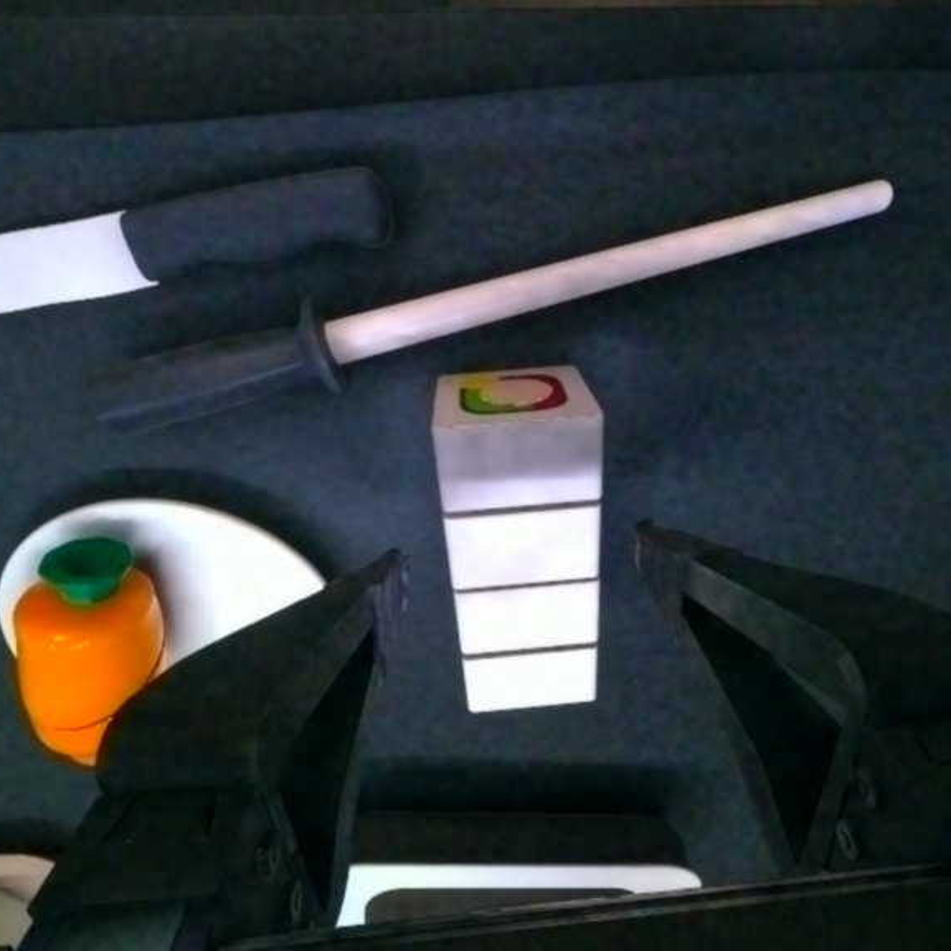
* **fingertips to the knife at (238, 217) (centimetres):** 10.1
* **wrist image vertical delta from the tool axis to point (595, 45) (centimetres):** 11.3 up
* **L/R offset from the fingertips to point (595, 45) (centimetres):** 1.6 to the right
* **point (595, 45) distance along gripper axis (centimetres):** 2.5
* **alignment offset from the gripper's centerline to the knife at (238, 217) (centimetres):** 6.0 to the left, then 8.1 up
